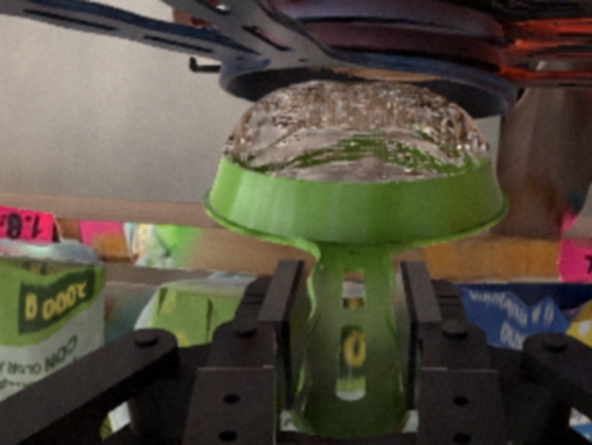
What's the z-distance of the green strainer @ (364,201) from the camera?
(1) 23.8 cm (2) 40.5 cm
1
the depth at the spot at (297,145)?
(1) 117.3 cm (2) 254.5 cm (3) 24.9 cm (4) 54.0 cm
3
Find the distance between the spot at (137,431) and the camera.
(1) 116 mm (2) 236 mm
1
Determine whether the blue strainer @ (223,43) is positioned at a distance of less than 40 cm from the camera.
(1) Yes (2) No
1
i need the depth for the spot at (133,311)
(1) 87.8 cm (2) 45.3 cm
2
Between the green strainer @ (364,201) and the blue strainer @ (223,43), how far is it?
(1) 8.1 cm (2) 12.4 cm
1
